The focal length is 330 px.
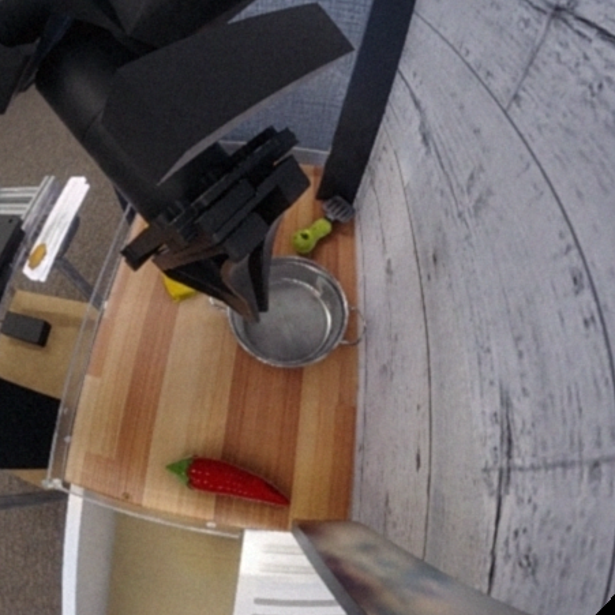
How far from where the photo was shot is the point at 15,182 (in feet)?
3.02

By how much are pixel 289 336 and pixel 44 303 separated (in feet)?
2.24

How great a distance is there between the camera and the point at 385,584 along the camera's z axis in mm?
105

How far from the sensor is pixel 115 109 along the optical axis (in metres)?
0.06

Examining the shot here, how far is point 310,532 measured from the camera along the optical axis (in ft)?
0.62

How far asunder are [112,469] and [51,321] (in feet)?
1.88

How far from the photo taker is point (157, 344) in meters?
0.27

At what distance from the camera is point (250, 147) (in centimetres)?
13.8

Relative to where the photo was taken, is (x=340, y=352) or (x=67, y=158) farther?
(x=67, y=158)

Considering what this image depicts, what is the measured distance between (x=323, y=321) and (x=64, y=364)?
1.978ft

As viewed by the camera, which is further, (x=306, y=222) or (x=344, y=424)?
(x=306, y=222)

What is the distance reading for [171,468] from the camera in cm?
21.1

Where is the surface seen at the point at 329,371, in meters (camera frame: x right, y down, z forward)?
(0.020, 0.056, 0.281)

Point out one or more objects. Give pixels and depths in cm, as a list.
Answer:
- red pepper (205,477): 20.6 cm
- silver metal pot (312,334): 29.0 cm

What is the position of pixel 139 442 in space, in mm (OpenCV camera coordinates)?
(-135, 116, 230)

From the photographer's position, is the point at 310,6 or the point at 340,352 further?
the point at 340,352

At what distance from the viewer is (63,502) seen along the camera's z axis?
0.56m

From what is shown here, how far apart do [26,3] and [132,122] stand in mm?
116
